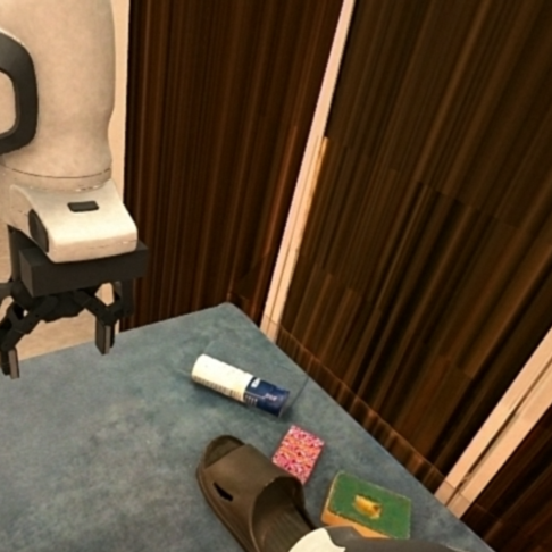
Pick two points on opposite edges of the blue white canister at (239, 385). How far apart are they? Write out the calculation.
Actual size ≈ 17.8 cm
Edges: (194, 366), (284, 404)
Size in pixels = √((284 - 194)² + (404 - 366)²) = 98 px
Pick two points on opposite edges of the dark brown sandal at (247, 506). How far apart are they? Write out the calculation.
Actual size ≈ 12.1 cm
Edges: (223, 526), (290, 473)
Size in pixels = √((290 - 223)² + (526 - 473)²) = 85 px
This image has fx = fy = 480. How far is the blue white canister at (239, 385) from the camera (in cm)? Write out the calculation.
Distance from the camera = focal length · actual size / size in pixels = 480 · 17.8 / 98 = 87.2 cm
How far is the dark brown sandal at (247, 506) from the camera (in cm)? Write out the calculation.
Distance from the camera = focal length · actual size / size in pixels = 480 · 12.1 / 85 = 68.3 cm
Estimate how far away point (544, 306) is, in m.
0.680
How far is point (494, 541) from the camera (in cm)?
87.6
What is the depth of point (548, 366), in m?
0.681
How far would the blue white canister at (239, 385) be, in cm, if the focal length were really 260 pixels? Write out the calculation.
Distance from the camera = focal length · actual size / size in pixels = 260 · 17.8 / 98 = 47.2 cm
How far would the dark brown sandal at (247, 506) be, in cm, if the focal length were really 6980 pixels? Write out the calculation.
Distance from the camera = focal length · actual size / size in pixels = 6980 · 12.1 / 85 = 993.6 cm
